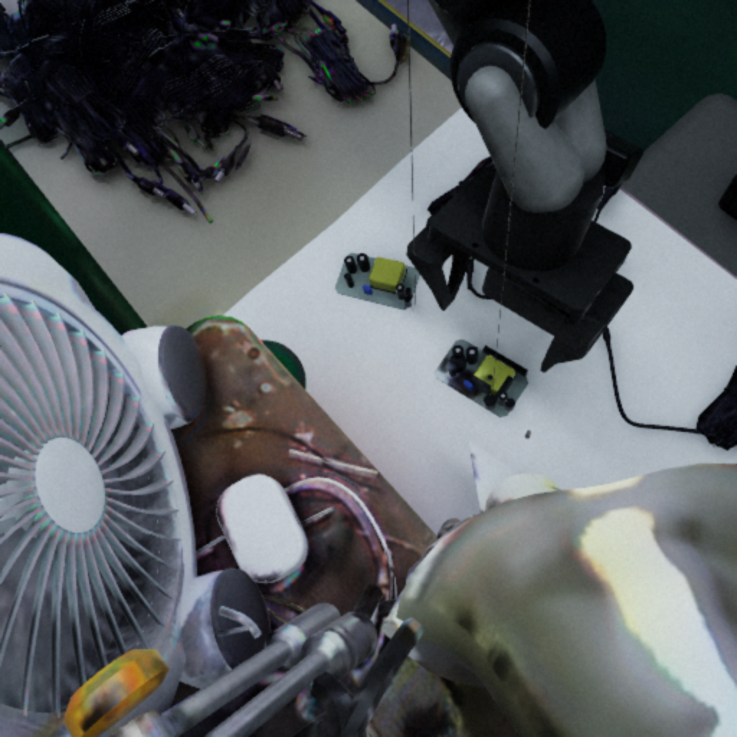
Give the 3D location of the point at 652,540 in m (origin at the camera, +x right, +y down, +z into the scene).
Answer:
(0.113, 0.068, 0.280)

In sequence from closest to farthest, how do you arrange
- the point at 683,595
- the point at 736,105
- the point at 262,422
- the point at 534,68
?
the point at 683,595, the point at 534,68, the point at 262,422, the point at 736,105

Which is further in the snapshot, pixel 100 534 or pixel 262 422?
pixel 262 422

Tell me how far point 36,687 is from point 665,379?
1.466ft

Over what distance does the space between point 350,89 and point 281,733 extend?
51.2cm

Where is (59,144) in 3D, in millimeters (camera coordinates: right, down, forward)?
(-296, -215, 677)

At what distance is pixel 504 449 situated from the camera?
0.527 meters

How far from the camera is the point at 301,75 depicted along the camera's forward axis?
66.0cm

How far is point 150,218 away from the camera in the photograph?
637 mm

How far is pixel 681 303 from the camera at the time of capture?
1.774ft

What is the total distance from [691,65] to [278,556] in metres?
1.442

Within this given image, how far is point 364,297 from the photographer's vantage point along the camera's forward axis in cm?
58.0

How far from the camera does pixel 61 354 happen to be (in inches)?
14.60

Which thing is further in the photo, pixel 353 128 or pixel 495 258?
pixel 353 128

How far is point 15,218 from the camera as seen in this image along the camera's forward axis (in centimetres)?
67.3

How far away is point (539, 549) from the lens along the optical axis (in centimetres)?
28.6

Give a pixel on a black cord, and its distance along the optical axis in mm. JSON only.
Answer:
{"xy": [723, 413], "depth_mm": 501}

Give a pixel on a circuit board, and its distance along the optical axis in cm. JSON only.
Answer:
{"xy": [464, 373], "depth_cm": 54.8}

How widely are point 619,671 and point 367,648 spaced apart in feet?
0.459

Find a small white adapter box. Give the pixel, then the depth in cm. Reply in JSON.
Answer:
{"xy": [269, 549], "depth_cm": 43.1}
